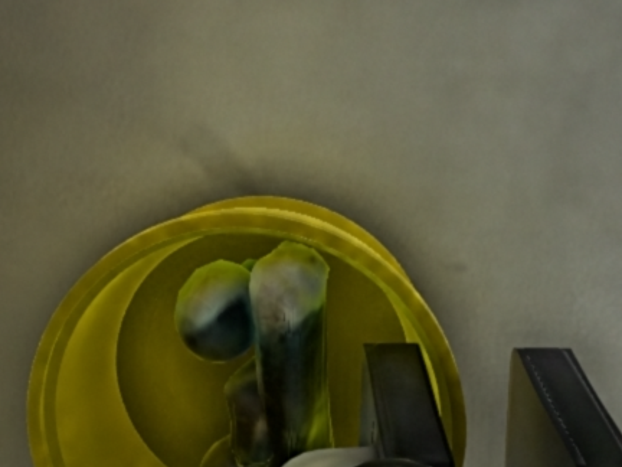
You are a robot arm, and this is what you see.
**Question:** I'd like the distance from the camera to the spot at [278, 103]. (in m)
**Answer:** The estimated depth of the spot at [278, 103] from the camera is 0.193 meters.

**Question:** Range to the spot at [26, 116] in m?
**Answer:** The depth of the spot at [26, 116] is 0.196 meters.

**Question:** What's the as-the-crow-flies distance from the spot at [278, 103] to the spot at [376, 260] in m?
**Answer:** In the real scene, the spot at [278, 103] and the spot at [376, 260] are separated by 0.043 meters, point to point.

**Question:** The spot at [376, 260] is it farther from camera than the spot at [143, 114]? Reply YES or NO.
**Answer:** NO

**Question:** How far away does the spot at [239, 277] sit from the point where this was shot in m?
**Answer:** Measured from the camera, the spot at [239, 277] is 0.172 meters away.

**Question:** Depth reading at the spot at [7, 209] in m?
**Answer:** From the viewpoint of this photo, the spot at [7, 209] is 0.199 meters away.

